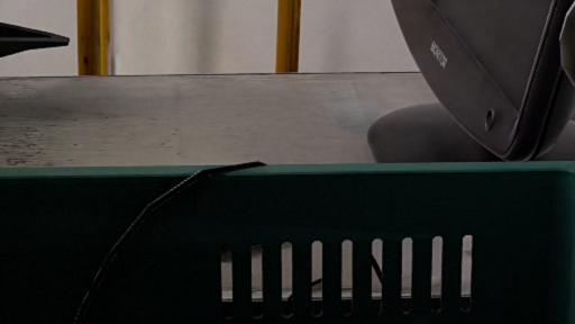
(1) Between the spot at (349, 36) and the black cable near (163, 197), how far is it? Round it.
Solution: About 1.9 meters, straight-line.
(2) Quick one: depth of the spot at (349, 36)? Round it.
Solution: Estimated at 2.8 meters.
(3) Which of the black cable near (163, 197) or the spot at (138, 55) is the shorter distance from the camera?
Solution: The black cable near (163, 197), I think.
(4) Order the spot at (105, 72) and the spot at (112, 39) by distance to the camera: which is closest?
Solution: Looks like the spot at (105, 72).
